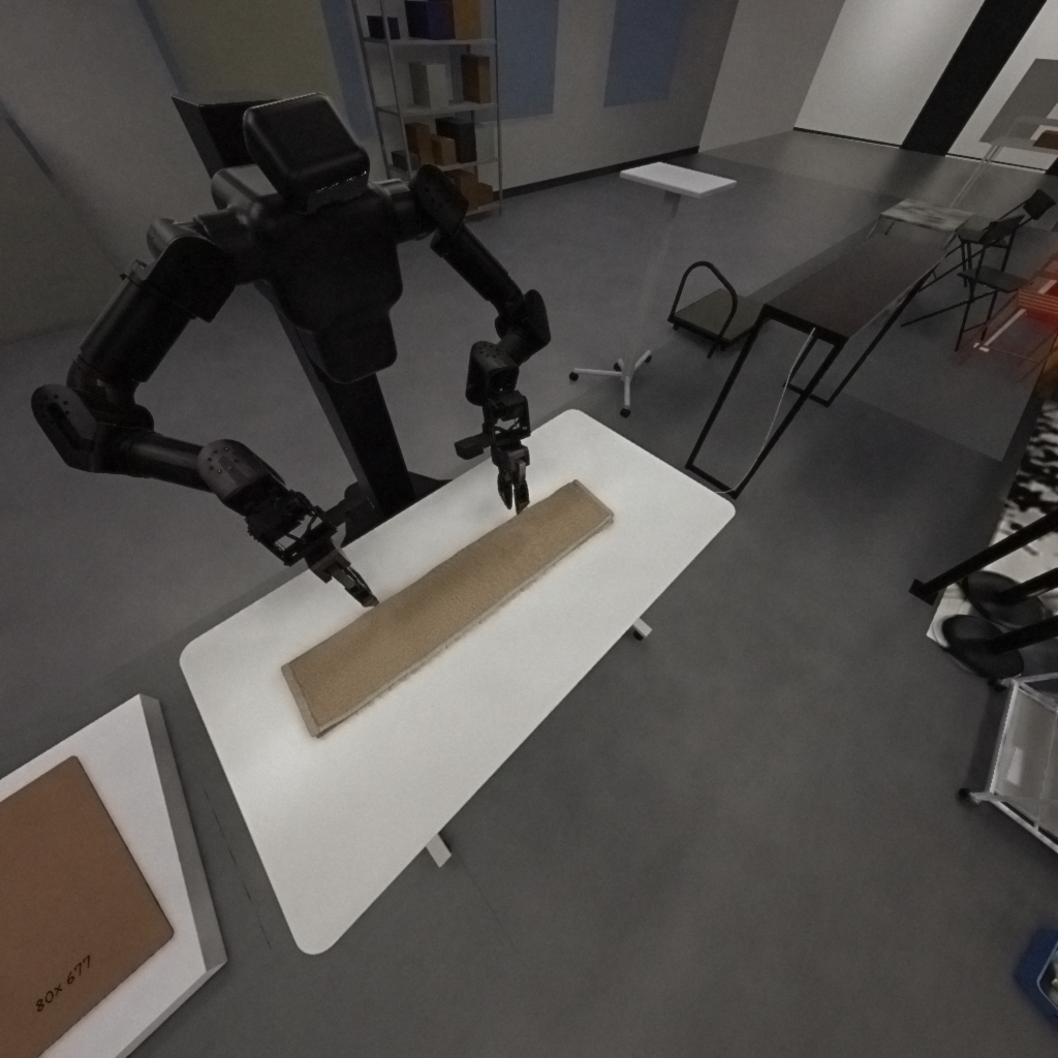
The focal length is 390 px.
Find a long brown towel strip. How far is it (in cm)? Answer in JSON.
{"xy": [337, 690], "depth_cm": 73.2}
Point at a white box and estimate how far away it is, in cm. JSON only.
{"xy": [135, 1006], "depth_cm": 94.8}
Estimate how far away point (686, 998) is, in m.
1.045
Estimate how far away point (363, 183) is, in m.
0.629
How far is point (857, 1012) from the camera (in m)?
1.040
